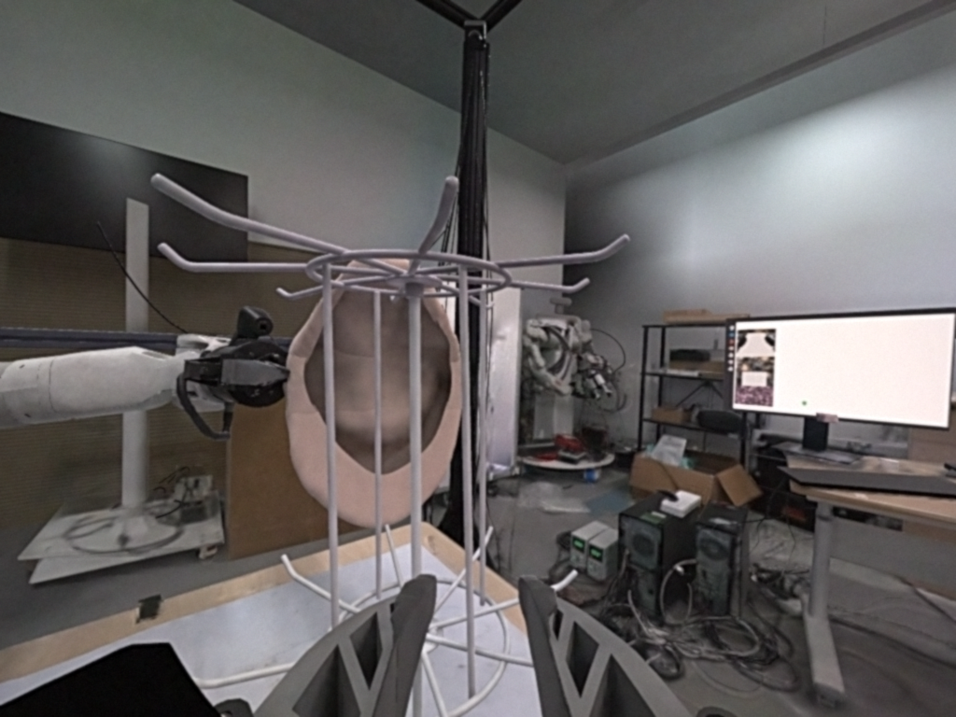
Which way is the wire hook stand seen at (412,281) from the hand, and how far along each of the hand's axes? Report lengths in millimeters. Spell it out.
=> Left thirty-one millimetres, up one hundred fourteen millimetres and forward seventy-six millimetres
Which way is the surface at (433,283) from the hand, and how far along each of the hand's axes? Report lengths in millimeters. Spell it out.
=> Left twenty-one millimetres, up one hundred fourteen millimetres and forward eighty millimetres
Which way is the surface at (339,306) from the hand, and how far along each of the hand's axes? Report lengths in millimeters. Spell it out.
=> Left one hundred thirty-four millimetres, up one hundred twenty millimetres and forward two hundred fifty-four millimetres
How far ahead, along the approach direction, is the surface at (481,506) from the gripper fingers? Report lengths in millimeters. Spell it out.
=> One hundred twelve millimetres
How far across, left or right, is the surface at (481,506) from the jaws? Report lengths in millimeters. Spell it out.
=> Right four millimetres
